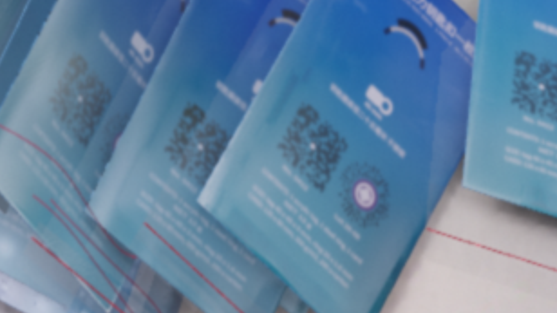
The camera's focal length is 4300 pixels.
Looking through the camera, the blue card seen at 100,37 is about 1.41 meters away.
Point 404,160 lies at roughly 1.48 meters from the camera.
Judging by eye, point 355,44 is 1.48 meters from the camera.
A straight line from point 33,190 to the blue card seen at 100,37 would be 0.06 meters long.
The photo places point 349,308 at a depth of 1.45 meters.
The depth of point 494,98 is 1.50 meters.
Point 85,17 appears at a camera distance of 1.40 meters.
